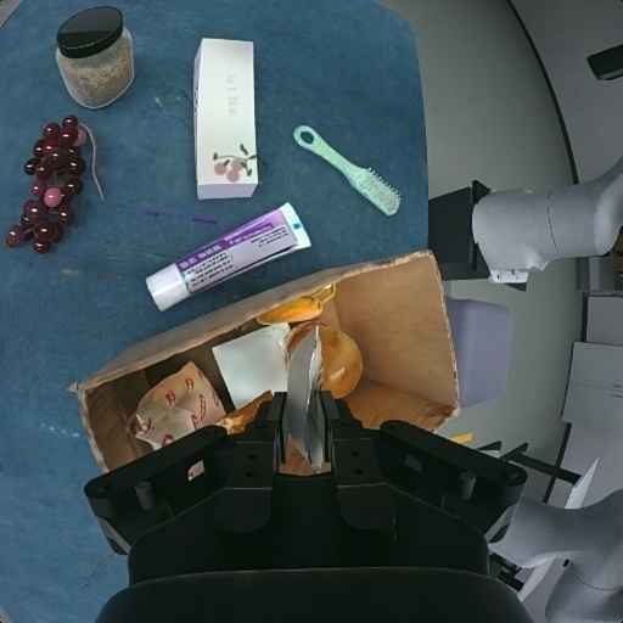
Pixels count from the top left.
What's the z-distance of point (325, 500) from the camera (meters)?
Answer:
0.068 m
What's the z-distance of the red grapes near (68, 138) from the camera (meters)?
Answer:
0.178 m
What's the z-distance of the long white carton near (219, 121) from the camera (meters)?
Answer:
0.239 m
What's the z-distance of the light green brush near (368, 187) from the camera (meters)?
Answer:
0.355 m
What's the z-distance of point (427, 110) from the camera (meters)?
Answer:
1.427 m
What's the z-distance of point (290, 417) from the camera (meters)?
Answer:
0.142 m
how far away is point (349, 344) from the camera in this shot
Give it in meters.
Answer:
0.294 m
